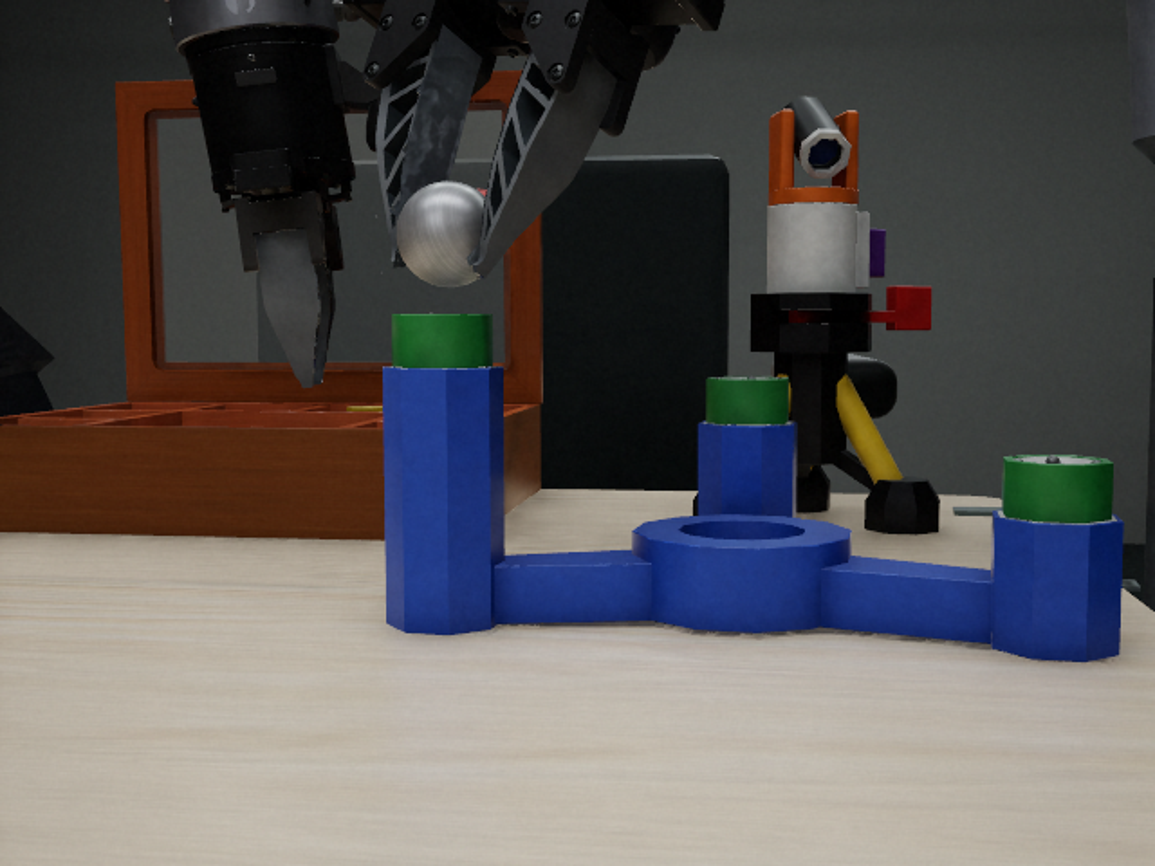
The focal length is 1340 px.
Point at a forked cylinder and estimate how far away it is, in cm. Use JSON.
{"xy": [822, 244], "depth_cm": 63.2}
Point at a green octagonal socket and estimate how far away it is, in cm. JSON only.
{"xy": [1045, 488], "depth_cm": 38.9}
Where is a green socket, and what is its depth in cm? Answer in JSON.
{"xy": [459, 341], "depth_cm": 42.1}
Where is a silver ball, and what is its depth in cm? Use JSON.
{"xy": [443, 233], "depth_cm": 41.8}
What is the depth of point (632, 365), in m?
1.20
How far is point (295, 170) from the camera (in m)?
0.60
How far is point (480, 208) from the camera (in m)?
0.42
